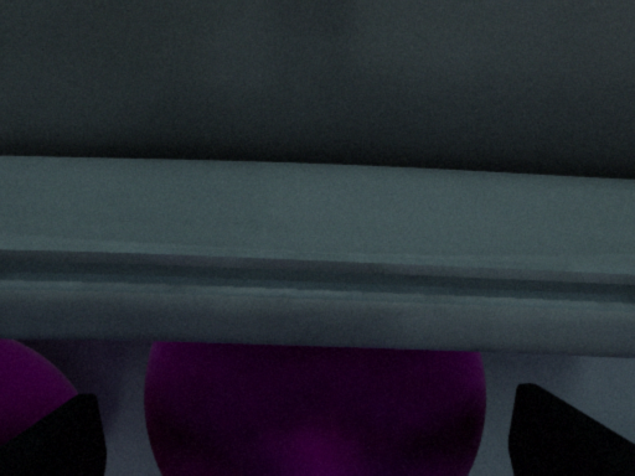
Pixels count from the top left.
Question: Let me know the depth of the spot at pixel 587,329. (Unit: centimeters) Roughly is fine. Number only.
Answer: 7

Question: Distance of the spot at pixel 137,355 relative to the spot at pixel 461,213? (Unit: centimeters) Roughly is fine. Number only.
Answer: 8

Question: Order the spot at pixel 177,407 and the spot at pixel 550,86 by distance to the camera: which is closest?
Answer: spot at pixel 177,407

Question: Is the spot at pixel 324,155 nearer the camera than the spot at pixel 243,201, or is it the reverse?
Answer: spot at pixel 243,201

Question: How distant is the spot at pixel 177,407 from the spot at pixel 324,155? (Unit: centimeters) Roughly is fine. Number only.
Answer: 6

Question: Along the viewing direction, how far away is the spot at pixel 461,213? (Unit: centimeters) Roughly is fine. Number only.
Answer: 12

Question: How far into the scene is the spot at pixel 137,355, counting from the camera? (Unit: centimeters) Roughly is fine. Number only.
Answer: 15

